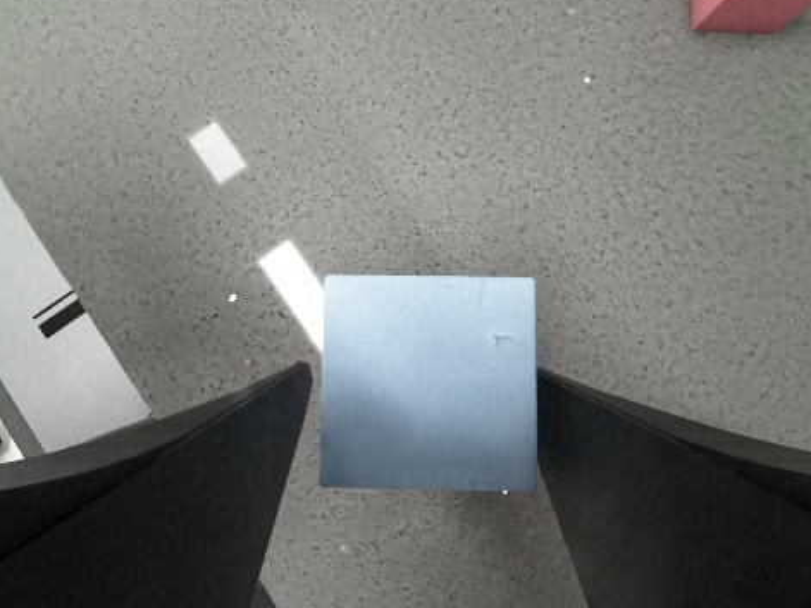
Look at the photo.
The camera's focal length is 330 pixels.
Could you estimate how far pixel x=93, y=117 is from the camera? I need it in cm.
~20.7 cm

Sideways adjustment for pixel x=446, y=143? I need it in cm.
right: 2.5 cm

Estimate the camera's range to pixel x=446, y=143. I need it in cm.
~20.5 cm

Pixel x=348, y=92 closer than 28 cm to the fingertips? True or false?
true

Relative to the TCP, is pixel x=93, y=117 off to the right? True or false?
false

